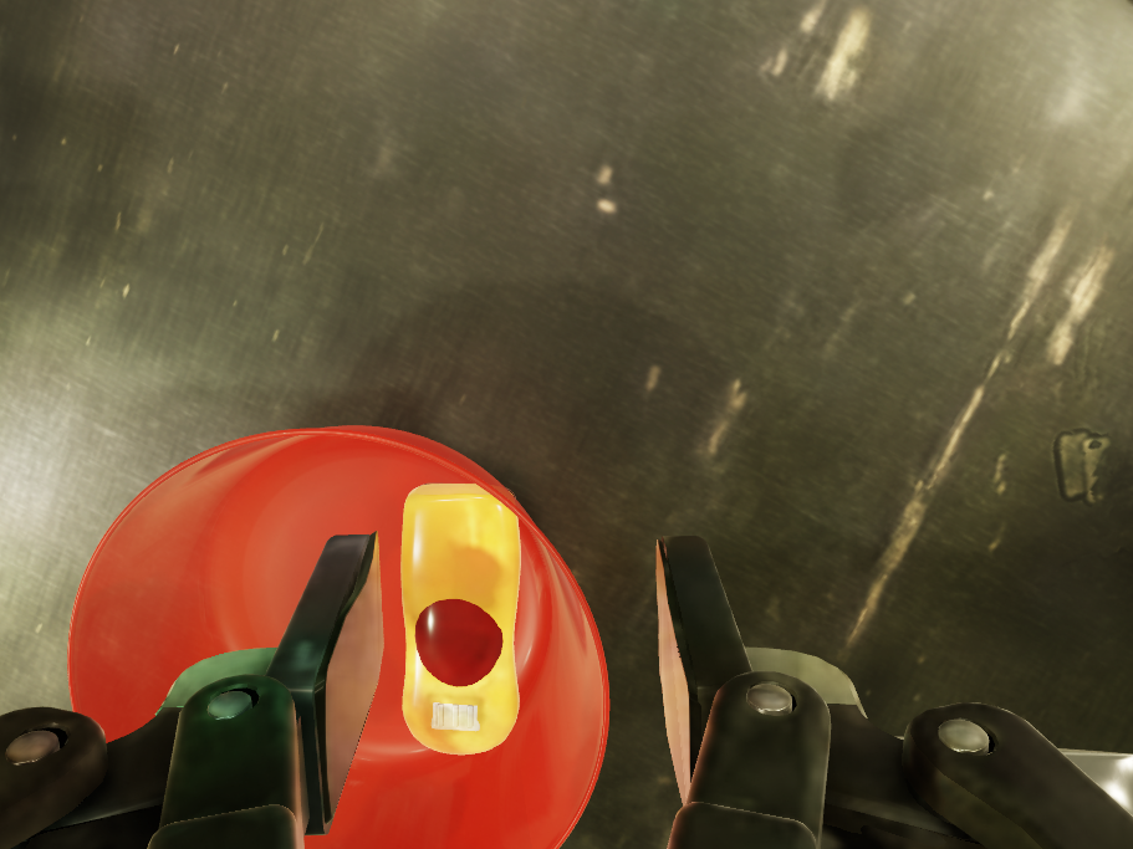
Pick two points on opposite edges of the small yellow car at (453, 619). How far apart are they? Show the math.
Real size ≈ 2.8 cm
Opposite edges: (404, 619), (516, 619)
Size in pixels = 516 − 404 = 112 px
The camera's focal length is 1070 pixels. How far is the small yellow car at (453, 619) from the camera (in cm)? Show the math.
Depth = focal length × real size ÷ size in pixels = 1070 × 2.8 ÷ 112 = 26.8 cm
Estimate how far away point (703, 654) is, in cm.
12.6
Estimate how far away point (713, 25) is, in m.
0.248
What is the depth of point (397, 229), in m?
0.262
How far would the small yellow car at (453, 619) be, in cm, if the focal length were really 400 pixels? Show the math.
Depth = focal length × real size ÷ size in pixels = 400 × 2.8 ÷ 112 = 10.0 cm
